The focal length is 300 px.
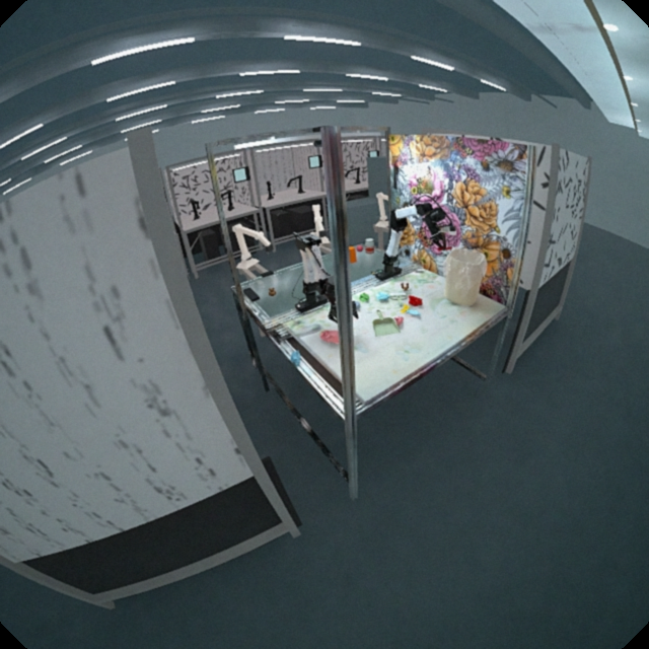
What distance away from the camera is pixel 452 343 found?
1362 mm

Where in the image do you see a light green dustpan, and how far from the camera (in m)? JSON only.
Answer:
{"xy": [386, 322], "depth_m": 1.550}

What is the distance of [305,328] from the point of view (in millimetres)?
1585

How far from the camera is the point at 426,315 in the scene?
5.164ft

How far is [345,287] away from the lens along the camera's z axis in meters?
0.80

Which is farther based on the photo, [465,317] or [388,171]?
[388,171]

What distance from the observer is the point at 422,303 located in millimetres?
1648

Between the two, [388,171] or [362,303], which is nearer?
[362,303]

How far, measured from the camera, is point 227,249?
1.65m

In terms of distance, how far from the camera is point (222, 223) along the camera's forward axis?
1559 millimetres

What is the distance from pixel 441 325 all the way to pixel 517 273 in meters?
0.56

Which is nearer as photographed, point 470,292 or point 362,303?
point 470,292

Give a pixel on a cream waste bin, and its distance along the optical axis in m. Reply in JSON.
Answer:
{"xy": [472, 298], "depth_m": 1.569}

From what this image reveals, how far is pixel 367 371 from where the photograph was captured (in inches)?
49.98

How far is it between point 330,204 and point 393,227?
3.813 ft

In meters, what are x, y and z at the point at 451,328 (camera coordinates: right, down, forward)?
(0.652, 0.018, 1.461)

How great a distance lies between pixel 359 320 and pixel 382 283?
458 millimetres

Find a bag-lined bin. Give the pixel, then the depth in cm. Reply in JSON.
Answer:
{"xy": [466, 261], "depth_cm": 164.3}

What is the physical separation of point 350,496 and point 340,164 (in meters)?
1.59

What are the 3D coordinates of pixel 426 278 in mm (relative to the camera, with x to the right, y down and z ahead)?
(683, -309, 1941)
